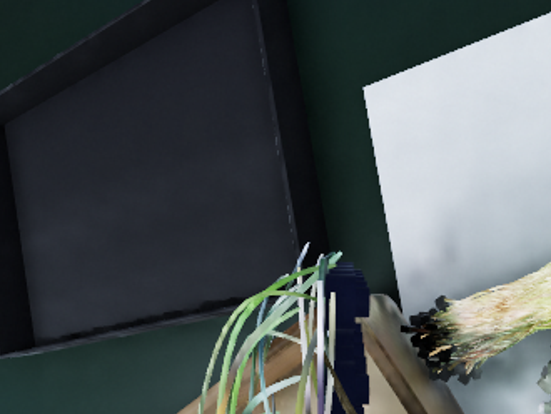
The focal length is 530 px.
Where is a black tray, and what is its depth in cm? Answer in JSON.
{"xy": [119, 182], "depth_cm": 36.7}
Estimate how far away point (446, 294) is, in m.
0.260
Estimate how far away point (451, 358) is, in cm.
23.5
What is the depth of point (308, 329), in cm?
12.2
